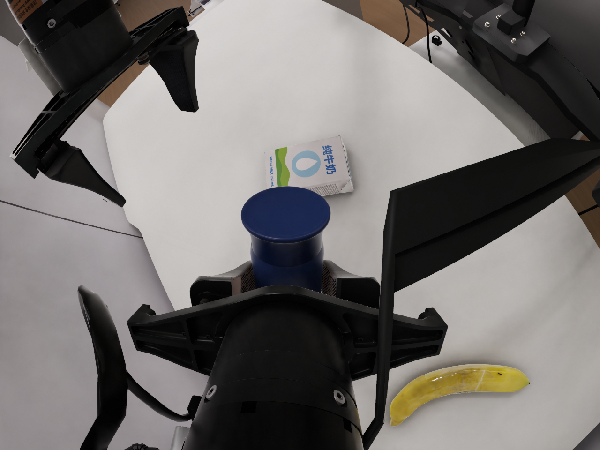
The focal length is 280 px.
**Let me know the depth of the yellow banana near <474, 378>.**
23.6 centimeters.

**Please determine how far apart pixel <440, 170> and the yellow banana near <474, 378> are.**
About 25.9 centimeters, straight-line.

**Can you tell how far pixel <46, 187> is from the camera?**
About 31.4 centimeters from the camera.

**Does pixel <261, 342> sit beyond the 20 centimeters mark from the camera? Yes or no?**
no

**What distance separates pixel <479, 399> from the camera?**
About 25.0 centimeters.

**Depth reading at pixel <428, 293>?**
30.2 centimeters or so.

**Which has the lower depth value, pixel <308, 236> or pixel <440, 170>?**
It's pixel <308, 236>.

